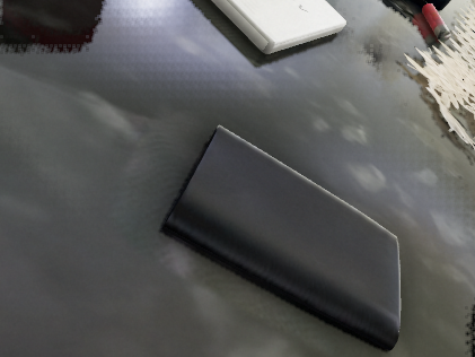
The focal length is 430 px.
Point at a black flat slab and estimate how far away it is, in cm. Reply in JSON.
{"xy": [225, 207], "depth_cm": 11.0}
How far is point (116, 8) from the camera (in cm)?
15.1
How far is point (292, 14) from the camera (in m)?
0.207
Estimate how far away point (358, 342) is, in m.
0.114
